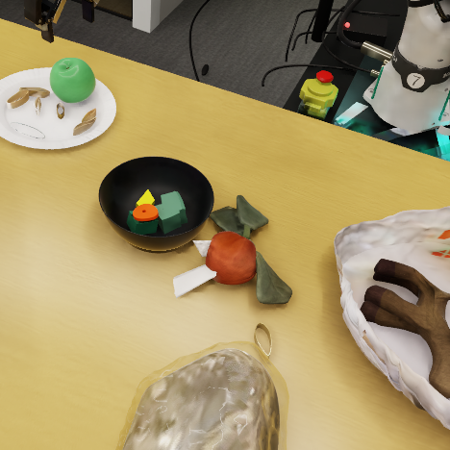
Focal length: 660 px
| the green fruit near <65, 82>_width (cm) | 8.0 |
| the plush vegetable observed depth (cm) | 93.0 |
| distance between the black bowl near <133, 171> and the green fruit near <65, 82> (cm) | 23.8 |
